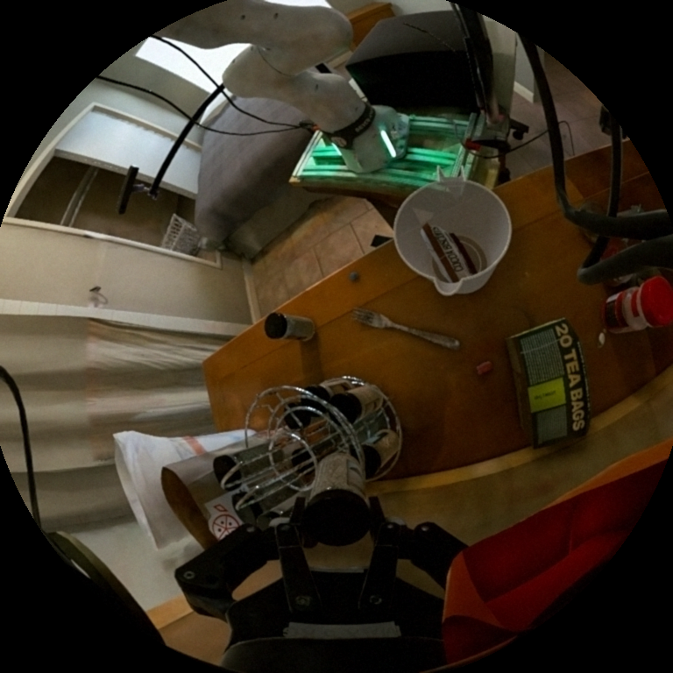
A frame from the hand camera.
Prompt: For the log: distance between the silver fork at pixel (x=383, y=321) and the plastic measuring jug at pixel (x=475, y=201)? Use a full sentence.
Response: The direct distance between the silver fork at pixel (x=383, y=321) and the plastic measuring jug at pixel (x=475, y=201) works out to 228 mm.

Prompt: Estimate how far from the lens the wire spice rack at pixel (x=353, y=440) is. Use a full sentence.
Response: Seen from the camera, the wire spice rack at pixel (x=353, y=440) lies at a depth of 214 mm.

Prompt: Looking at this photo, what's the depth of the plastic measuring jug at pixel (x=475, y=201)? Use a full sentence.
Response: In camera coordinates, the plastic measuring jug at pixel (x=475, y=201) has a depth of 235 mm.

Prompt: Which is the more distant of the spot at (x=527, y=449) and the green box at pixel (x=543, y=395)? Use a full sentence.
Response: Of the spot at (x=527, y=449) and the green box at pixel (x=543, y=395), the more distant from the viewpoint is the spot at (x=527, y=449).

Prompt: Between the spot at (x=205, y=540) and the spot at (x=328, y=238), which is nearer the lens? Use a full sentence.
Response: Comparing the spot at (x=328, y=238) with the spot at (x=205, y=540), the nearer to the camera is the spot at (x=205, y=540).

Prompt: What depth does the camera see the silver fork at pixel (x=383, y=321) at? Use a full sentence.
Response: From the viewpoint of this photo, the silver fork at pixel (x=383, y=321) is 384 mm away.

Prompt: So how far away from us is the spot at (x=420, y=167) in this picture? Use a full sentence.
Response: In this image, the depth of the spot at (x=420, y=167) is roughly 448 mm.

Prompt: I want to know how far the spot at (x=552, y=235) is from the camera. Tell me briefly.
Response: The spot at (x=552, y=235) is at a depth of 241 mm.

